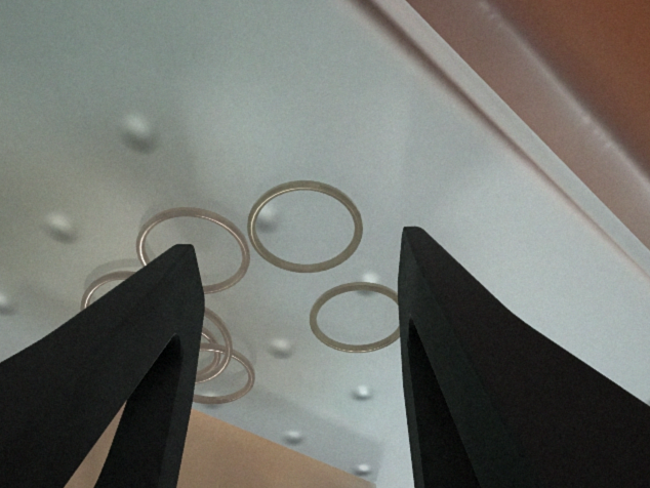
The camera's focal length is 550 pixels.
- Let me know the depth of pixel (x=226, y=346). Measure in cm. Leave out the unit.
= 11.0
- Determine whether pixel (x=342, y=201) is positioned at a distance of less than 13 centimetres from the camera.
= Yes.
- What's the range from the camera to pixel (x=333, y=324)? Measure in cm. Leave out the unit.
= 11.4
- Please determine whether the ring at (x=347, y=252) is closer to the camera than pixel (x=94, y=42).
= No.
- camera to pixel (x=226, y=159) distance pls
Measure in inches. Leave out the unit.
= 3.5
